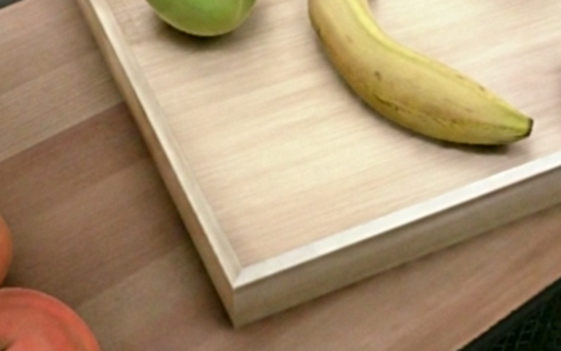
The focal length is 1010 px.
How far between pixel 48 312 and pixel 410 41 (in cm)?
28.9

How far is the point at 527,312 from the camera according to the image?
19.88 inches

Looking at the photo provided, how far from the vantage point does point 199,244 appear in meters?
0.501

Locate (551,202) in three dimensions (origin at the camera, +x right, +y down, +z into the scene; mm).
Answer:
(143, 14, 525)

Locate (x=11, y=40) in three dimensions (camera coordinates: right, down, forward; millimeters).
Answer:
(-158, -79, 611)

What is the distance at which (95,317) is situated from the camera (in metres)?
0.489

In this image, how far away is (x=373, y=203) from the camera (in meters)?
0.527

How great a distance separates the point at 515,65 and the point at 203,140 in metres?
0.190

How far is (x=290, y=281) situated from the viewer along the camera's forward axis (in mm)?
472

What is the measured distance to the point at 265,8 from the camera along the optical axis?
62.4 centimetres

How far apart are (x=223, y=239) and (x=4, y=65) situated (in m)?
0.205

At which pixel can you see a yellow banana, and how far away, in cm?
[451, 94], 53.2 cm

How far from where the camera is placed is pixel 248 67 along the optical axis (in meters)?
0.591

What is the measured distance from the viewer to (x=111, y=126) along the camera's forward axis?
568 millimetres

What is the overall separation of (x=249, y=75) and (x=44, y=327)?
0.747 feet
